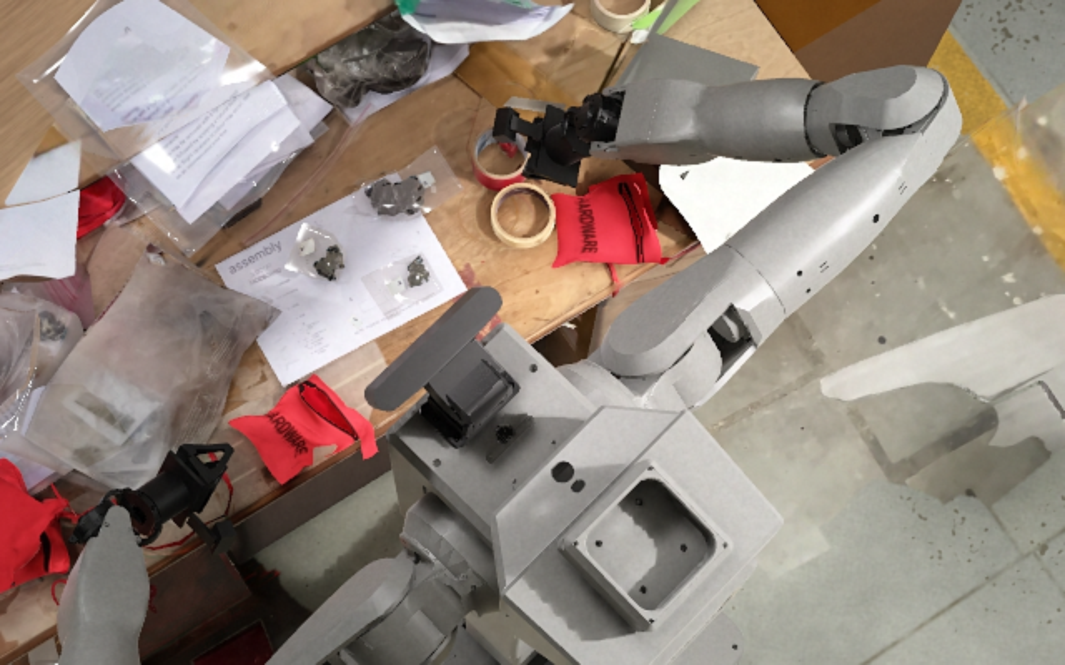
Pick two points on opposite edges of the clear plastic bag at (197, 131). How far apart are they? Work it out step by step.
Real span ≈ 36.0 cm
Opposite edges: (83, 16), (262, 196)
Apparent span = √((262 − 83)² + (196 − 16)²) = 254 px
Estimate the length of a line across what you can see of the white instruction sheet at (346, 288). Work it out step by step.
Real span ≈ 21.1 cm
Opposite edges: (308, 216), (373, 338)
Apparent span = √((373 − 308)² + (338 − 216)²) = 138 px
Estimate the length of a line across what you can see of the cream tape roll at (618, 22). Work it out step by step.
Real span ≈ 7.9 cm
Opposite edges: (592, 16), (643, 16)
Apparent span = 643 − 592 = 51 px
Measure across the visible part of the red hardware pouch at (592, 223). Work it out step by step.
Real span ≈ 14.5 cm
Opposite edges: (556, 225), (650, 222)
Apparent span = √((650 − 556)² + (225 − 222)²) = 94 px
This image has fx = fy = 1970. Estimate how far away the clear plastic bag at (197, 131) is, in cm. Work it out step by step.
Distance from the camera = focal length × real span / apparent span = 1970 × 36.0 / 254 = 279.2 cm
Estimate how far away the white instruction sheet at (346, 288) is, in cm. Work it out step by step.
Distance from the camera = focal length × real span / apparent span = 1970 × 21.1 / 138 = 301.2 cm
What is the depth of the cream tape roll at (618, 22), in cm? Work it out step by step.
Distance from the camera = focal length × real span / apparent span = 1970 × 7.9 / 51 = 305.2 cm
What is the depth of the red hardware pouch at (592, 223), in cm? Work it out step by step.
Distance from the camera = focal length × real span / apparent span = 1970 × 14.5 / 94 = 303.9 cm
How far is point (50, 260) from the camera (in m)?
2.706
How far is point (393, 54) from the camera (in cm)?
292.3
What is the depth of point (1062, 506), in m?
3.621
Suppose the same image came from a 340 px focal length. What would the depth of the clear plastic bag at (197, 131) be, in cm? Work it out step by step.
Distance from the camera = focal length × real span / apparent span = 340 × 36.0 / 254 = 48.2 cm
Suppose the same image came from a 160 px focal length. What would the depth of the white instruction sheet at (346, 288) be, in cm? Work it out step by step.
Distance from the camera = focal length × real span / apparent span = 160 × 21.1 / 138 = 24.5 cm
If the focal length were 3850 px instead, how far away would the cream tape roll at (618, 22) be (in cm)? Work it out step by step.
Distance from the camera = focal length × real span / apparent span = 3850 × 7.9 / 51 = 596.4 cm
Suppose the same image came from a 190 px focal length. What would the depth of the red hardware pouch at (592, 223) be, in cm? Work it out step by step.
Distance from the camera = focal length × real span / apparent span = 190 × 14.5 / 94 = 29.3 cm
